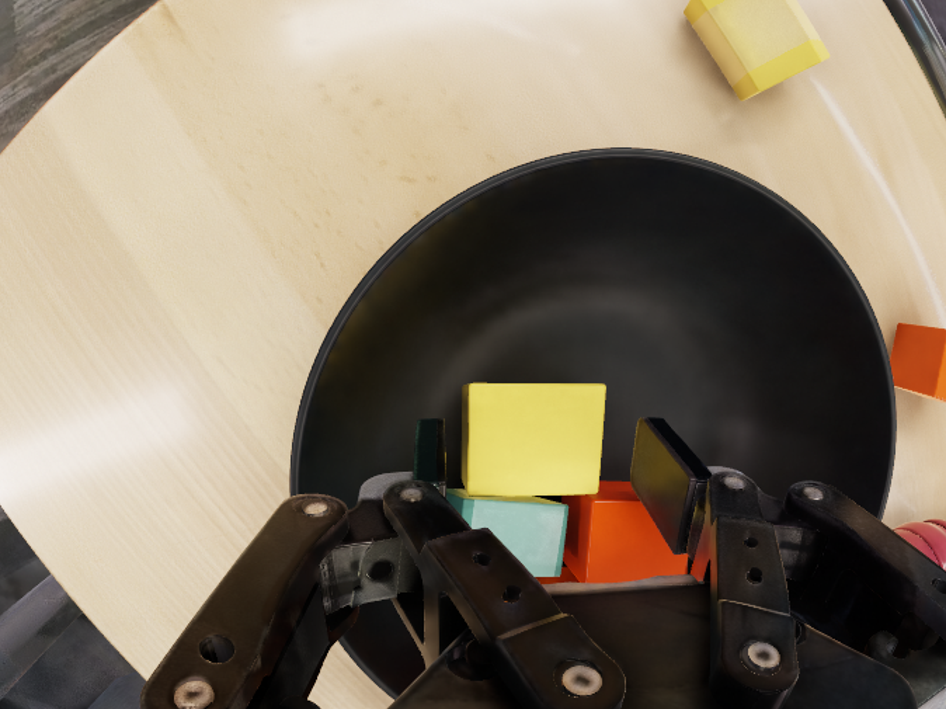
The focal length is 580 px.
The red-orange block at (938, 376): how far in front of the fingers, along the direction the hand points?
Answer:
Around 7 millimeters to go.
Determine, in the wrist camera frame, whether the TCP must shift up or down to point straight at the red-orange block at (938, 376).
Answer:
It's up.
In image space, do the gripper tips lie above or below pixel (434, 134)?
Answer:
In the image, the gripper tips are below pixel (434, 134).
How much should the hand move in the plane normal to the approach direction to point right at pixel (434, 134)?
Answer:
Approximately 28 millimeters to the left and 89 millimeters up.
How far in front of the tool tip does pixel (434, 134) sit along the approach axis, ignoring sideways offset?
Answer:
Pixel (434, 134) is 51 millimeters ahead.
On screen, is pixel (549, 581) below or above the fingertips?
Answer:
In the image, pixel (549, 581) is below the fingertips.
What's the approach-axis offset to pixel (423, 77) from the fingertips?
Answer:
Something like 54 millimeters.
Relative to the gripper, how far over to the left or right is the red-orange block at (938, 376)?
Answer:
Just about 164 millimeters to the right.
